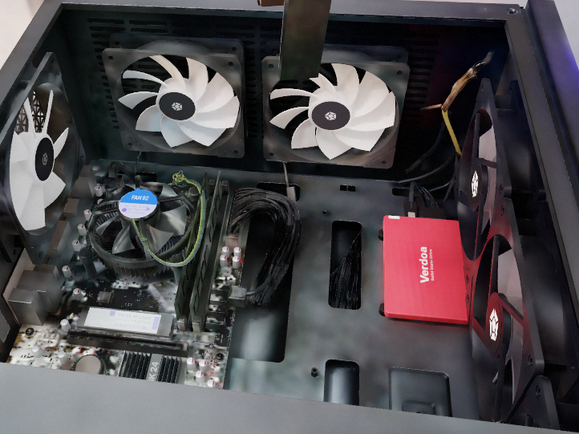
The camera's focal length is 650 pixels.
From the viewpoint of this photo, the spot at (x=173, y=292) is 0.544 metres away.
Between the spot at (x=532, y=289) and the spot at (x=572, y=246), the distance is 0.042 metres.
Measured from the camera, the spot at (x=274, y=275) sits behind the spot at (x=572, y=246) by 0.213 metres.
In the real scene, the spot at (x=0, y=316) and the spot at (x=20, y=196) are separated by 0.154 metres, point to point.
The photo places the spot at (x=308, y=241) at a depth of 0.593 metres.
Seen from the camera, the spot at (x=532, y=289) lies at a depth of 0.389 metres.
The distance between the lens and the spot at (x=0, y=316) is 0.559 metres.
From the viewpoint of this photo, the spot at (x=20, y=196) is 0.459 metres away.
